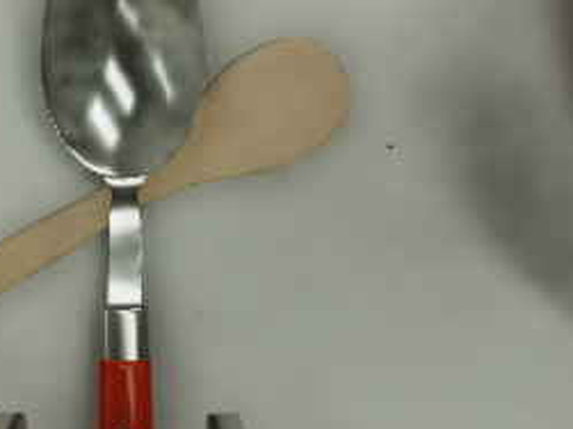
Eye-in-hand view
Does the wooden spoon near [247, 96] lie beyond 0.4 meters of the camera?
No.
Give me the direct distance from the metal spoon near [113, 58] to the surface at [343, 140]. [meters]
It's about 0.06 meters.
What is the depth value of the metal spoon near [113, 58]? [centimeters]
That's 21 centimeters.
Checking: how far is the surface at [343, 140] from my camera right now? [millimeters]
I'd say 228 millimeters.
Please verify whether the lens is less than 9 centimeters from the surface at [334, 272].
No.
